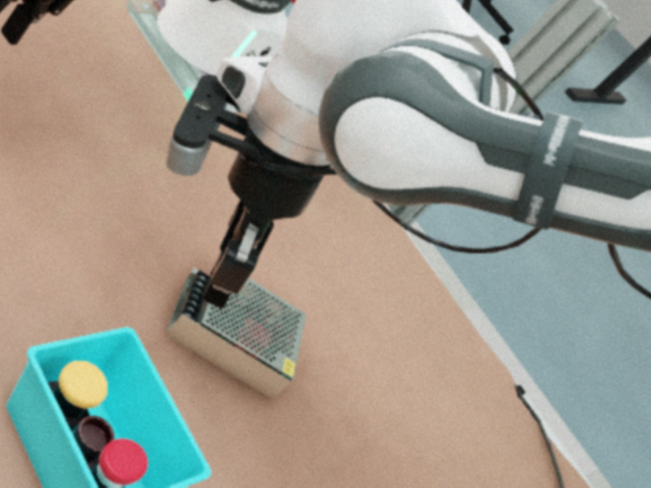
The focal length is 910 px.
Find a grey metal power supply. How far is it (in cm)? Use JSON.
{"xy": [217, 337], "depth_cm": 90.2}
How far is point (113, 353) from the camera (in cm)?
79.7
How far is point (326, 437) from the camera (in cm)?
94.0
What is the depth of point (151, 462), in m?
0.770
